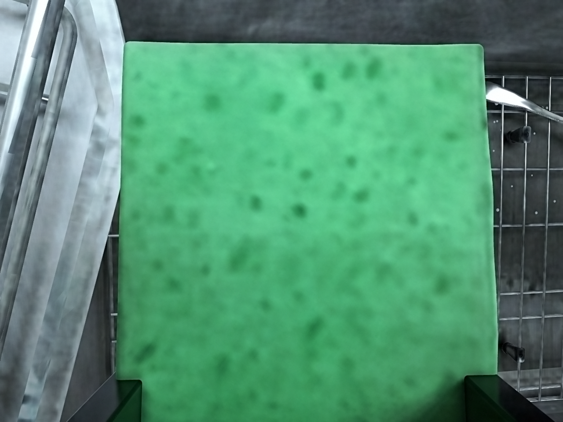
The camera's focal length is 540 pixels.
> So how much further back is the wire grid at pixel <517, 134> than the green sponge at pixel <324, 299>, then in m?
By about 0.460 meters.
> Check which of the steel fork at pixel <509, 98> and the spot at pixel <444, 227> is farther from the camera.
The steel fork at pixel <509, 98>, by depth.
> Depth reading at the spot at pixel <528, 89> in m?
0.557 meters.
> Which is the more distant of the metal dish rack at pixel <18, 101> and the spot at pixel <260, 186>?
the metal dish rack at pixel <18, 101>
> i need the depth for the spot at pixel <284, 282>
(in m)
It's roughly 0.106 meters from the lens.
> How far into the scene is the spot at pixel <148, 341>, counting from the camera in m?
Maybe 0.104 meters.
